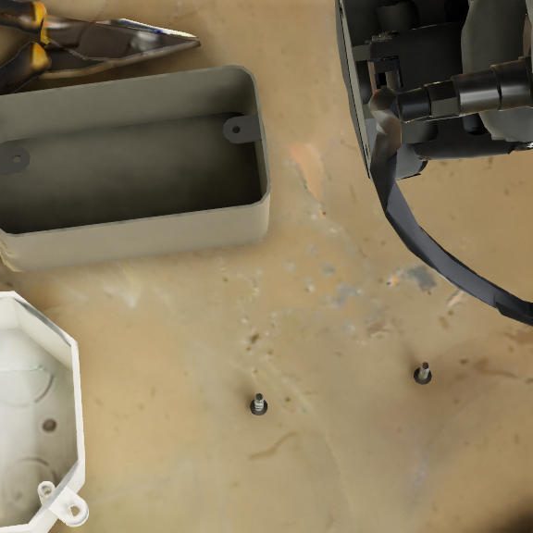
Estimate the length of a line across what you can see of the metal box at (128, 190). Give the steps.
True size ≈ 6.7 cm
Endpoints: (114, 80), (137, 257)
Apparent size = √((137 - 114)² + (257 - 80)²) = 178 px
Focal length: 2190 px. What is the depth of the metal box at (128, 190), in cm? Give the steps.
Distance = focal length × true size / apparent size = 2190 × 6.7 / 178 = 82.4 cm
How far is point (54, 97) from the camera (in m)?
0.82
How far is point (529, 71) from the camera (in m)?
0.48
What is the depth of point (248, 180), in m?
0.84
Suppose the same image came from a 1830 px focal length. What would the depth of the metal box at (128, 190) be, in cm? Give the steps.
Distance = focal length × true size / apparent size = 1830 × 6.7 / 178 = 68.9 cm
